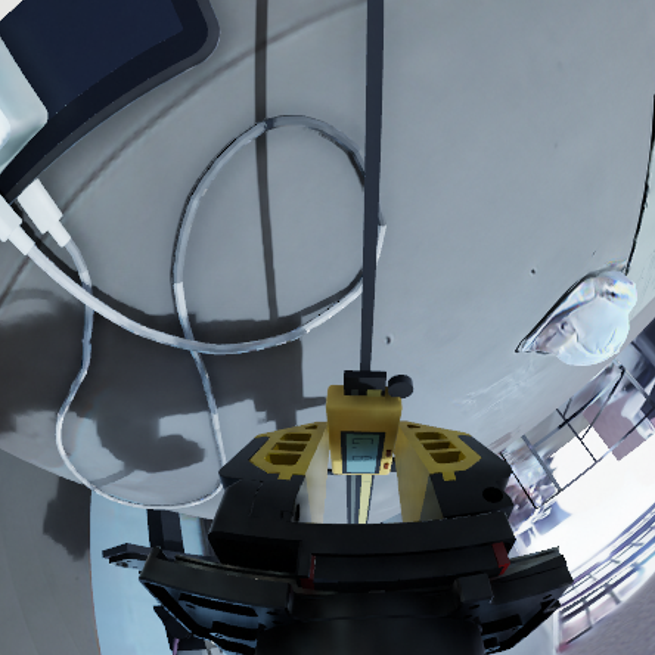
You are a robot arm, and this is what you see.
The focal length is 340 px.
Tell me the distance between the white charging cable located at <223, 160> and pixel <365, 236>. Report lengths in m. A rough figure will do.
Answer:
My estimate is 0.06 meters.
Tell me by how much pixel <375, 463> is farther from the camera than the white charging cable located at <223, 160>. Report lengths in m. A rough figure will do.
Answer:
0.05 meters.
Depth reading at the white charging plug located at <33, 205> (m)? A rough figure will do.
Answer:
It's roughly 0.08 meters from the lens.
